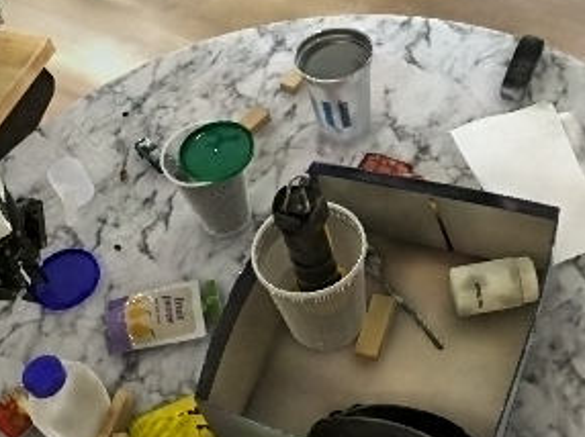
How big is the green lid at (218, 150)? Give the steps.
Actual size ~ 8.7 cm
Opposite edges: (180, 163), (253, 139)
Size in pixels = sqrt((253 - 180)**2 + (163 - 139)**2) = 77 px
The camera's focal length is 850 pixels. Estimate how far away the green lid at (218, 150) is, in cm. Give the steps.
Depth = focal length * actual size / size in pixels = 850 * 8.7 / 77 = 96.0 cm
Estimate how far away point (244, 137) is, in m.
0.965
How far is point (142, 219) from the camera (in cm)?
108.8
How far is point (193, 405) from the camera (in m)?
0.914
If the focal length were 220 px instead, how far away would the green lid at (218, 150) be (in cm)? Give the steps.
Depth = focal length * actual size / size in pixels = 220 * 8.7 / 77 = 24.9 cm
